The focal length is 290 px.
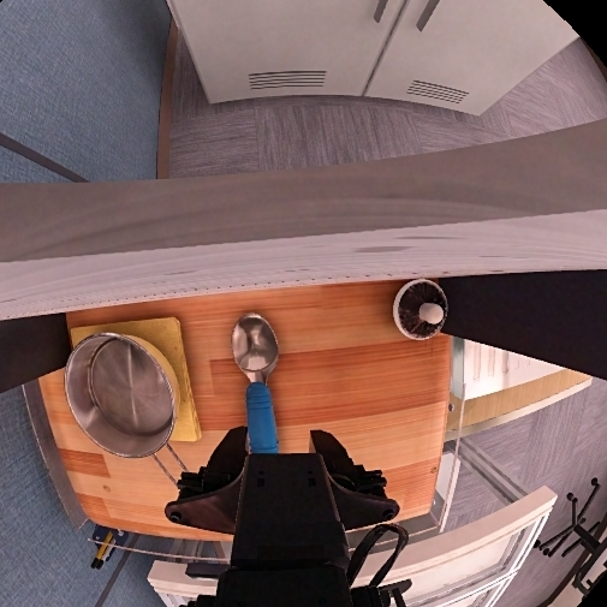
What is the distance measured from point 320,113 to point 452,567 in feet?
3.701

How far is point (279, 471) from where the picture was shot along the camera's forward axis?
8.3cm

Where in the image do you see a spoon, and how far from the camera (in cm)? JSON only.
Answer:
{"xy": [263, 351], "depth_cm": 21.0}

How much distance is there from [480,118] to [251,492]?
124.2cm

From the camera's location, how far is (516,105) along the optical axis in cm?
80.5

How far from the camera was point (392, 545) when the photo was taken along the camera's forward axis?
440mm

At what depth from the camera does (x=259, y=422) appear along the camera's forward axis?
20.3cm

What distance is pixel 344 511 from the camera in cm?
9.6

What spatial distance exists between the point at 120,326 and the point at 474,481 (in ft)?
4.060

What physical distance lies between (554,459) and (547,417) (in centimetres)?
33.8

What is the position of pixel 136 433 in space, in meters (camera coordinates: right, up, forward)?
(-0.140, -0.110, 0.198)

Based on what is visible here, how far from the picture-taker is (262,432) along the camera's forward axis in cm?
20.3

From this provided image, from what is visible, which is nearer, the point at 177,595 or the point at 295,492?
the point at 295,492

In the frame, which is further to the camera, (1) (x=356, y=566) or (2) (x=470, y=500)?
(2) (x=470, y=500)

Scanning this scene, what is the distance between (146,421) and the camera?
19.9cm

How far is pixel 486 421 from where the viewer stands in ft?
1.071

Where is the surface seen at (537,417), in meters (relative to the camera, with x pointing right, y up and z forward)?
(0.992, -0.445, 0.858)

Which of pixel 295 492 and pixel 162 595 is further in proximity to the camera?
pixel 162 595

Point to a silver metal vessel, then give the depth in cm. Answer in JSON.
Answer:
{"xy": [142, 384], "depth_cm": 19.7}
